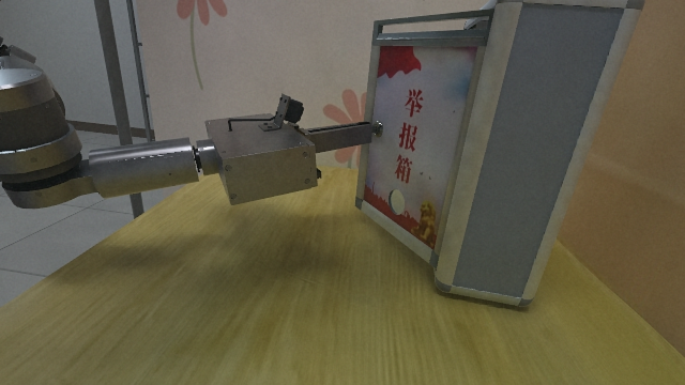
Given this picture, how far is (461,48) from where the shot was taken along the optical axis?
0.963ft

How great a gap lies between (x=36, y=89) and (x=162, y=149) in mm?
94

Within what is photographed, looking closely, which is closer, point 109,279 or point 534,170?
point 534,170

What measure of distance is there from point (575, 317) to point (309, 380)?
0.899 ft

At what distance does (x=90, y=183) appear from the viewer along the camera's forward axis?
0.290 m

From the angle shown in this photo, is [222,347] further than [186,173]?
No

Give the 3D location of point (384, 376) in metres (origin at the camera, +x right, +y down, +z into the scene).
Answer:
(0.032, 0.141, 0.249)

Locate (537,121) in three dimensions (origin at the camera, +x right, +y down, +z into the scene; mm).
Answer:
(158, -58, 263)

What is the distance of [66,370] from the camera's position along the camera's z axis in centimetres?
23.3

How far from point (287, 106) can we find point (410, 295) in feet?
0.778

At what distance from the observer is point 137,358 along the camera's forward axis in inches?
9.70

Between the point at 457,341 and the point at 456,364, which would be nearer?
the point at 456,364

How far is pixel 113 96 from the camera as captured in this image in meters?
0.765

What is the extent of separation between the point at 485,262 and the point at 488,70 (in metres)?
0.177

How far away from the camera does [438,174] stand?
0.337 metres

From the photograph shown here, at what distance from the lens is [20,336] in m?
0.256

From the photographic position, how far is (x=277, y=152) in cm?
28.7
